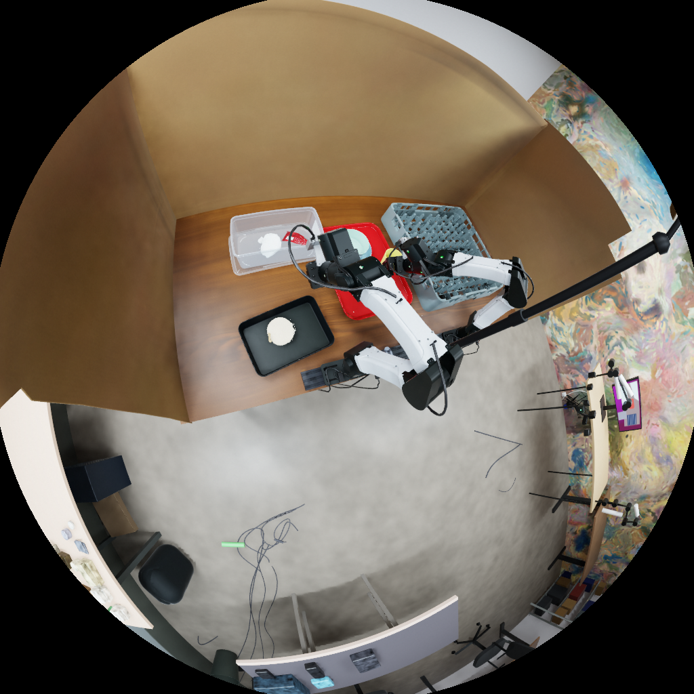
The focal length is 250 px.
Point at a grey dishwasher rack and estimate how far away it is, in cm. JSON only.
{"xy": [390, 225], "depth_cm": 96.9}
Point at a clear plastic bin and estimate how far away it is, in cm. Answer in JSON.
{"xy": [283, 219], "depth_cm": 81.0}
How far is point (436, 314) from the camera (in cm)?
97.3
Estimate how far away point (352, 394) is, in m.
1.586
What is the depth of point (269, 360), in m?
0.748
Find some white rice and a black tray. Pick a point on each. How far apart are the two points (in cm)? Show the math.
White rice: pixel (276, 328), depth ≈ 76.5 cm
Black tray: pixel (312, 318), depth ≈ 81.7 cm
Offset across the image ≈ 11.4 cm
Depth offset = 81.7 − 76.5 = 5.2 cm
Straight-line distance = √(offset across the image² + depth offset²) = √(11.4² + 5.2²) = 12.5 cm
